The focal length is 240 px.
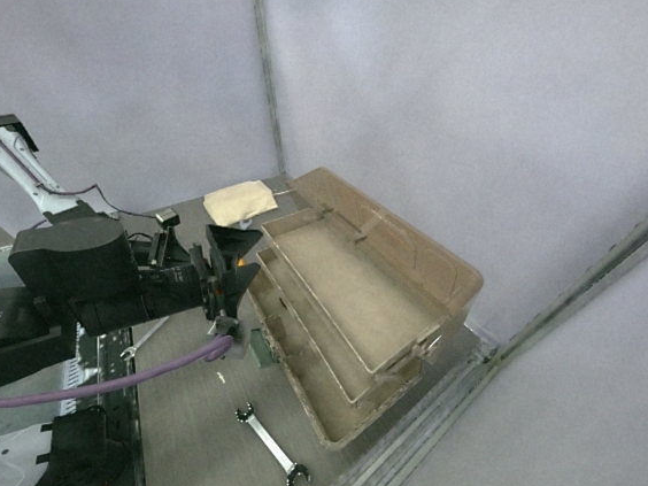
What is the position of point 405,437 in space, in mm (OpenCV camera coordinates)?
(160, 380, 446)

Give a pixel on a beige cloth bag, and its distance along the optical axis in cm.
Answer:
(225,214), 98.5 cm

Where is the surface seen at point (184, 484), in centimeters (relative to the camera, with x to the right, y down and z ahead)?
(-23.4, 40.9, 40.4)

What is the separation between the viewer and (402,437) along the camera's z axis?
446 millimetres

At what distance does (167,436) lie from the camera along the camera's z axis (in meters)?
0.456

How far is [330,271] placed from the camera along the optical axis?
19.27 inches

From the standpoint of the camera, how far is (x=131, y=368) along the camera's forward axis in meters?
0.557

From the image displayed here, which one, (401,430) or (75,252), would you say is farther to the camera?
(401,430)

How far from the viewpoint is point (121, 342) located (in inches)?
23.73

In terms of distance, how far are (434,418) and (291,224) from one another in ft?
1.748

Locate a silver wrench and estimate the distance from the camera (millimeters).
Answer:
[248, 416], 466 millimeters

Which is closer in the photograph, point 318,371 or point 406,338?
point 406,338

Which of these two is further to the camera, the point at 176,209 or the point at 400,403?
the point at 176,209

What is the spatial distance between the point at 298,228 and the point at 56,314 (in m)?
0.424

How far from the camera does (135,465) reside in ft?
1.418

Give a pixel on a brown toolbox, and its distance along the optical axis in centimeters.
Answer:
(378, 331), 38.7 centimeters

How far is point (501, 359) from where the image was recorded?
1.831ft

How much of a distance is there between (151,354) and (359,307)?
51.5 centimetres

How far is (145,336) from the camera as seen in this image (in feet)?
1.992

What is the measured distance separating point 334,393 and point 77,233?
0.486 meters
